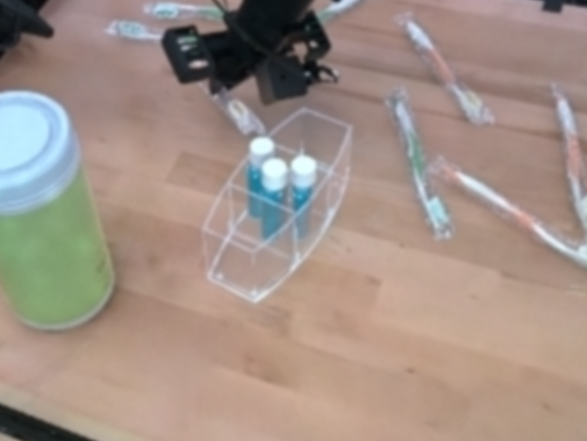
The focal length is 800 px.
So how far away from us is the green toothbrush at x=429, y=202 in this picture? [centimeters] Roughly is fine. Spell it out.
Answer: eighty-two centimetres
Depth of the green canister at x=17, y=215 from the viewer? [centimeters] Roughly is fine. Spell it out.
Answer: sixty centimetres
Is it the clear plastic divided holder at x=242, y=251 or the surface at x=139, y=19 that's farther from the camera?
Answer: the surface at x=139, y=19
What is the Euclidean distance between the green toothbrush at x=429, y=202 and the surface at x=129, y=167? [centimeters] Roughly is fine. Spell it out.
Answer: thirty-two centimetres
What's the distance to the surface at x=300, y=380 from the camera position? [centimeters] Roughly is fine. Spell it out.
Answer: seventy-one centimetres
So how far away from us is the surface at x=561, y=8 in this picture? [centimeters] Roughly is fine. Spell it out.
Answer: one hundred three centimetres
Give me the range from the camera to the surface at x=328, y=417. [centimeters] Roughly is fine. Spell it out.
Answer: sixty-eight centimetres
